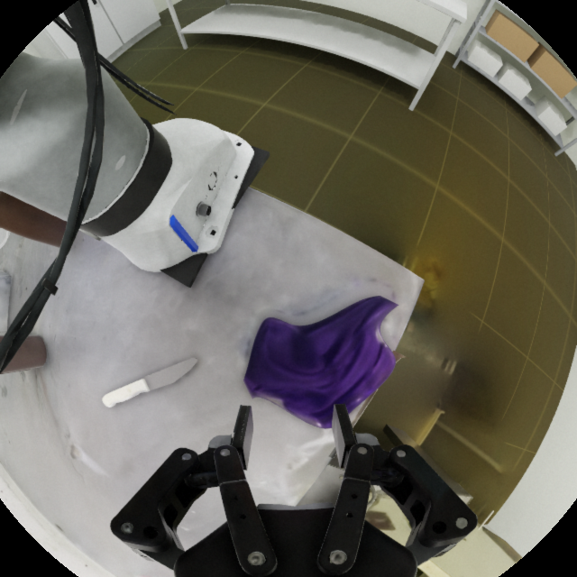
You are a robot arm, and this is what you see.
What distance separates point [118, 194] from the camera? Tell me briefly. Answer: About 143mm from the camera.
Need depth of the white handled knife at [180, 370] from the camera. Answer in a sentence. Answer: The camera is 264mm from the white handled knife at [180, 370].
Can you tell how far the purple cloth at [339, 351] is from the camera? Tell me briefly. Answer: Depth: 262mm.
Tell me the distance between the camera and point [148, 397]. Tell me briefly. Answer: Maybe 263mm.
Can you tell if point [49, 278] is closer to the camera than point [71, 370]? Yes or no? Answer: yes
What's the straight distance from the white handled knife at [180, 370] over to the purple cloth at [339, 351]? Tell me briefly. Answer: About 188mm, straight-line.
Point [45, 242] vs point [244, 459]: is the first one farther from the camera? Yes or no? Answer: yes
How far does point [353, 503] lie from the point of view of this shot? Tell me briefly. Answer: Close to 64mm.
